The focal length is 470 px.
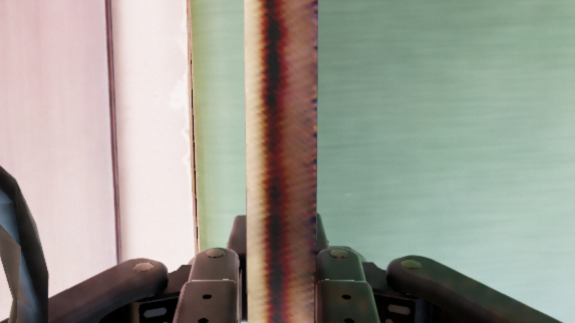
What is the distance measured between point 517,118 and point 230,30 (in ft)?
0.997

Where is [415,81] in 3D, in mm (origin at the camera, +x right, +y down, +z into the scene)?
(129, -81, 470)

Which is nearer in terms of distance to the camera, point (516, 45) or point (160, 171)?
point (516, 45)

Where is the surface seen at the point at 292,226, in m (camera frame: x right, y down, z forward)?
(0.001, 0.018, 0.129)

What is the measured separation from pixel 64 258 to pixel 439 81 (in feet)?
1.462

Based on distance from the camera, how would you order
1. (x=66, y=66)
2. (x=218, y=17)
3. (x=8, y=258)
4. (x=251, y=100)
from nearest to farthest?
(x=8, y=258) < (x=251, y=100) < (x=218, y=17) < (x=66, y=66)

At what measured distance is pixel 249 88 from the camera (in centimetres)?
12.3

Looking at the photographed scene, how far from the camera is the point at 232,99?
0.469m

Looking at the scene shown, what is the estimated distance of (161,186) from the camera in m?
0.529

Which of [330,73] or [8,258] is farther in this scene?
[330,73]

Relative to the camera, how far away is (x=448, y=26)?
463 millimetres

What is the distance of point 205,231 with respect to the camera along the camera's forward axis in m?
0.500

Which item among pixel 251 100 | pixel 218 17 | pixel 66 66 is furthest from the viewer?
pixel 66 66

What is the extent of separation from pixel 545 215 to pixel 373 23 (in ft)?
0.879

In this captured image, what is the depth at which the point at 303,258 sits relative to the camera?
0.130 metres

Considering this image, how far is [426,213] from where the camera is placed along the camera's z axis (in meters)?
0.490

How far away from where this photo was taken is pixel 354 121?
0.475 metres

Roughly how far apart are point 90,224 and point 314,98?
1.501 ft

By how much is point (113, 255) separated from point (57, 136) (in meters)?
0.143

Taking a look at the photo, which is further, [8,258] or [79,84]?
[79,84]

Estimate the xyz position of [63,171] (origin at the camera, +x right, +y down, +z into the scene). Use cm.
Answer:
(-24.4, 1.0, 50.4)

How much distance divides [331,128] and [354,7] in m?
0.122

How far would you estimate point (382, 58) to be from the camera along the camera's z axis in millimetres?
466
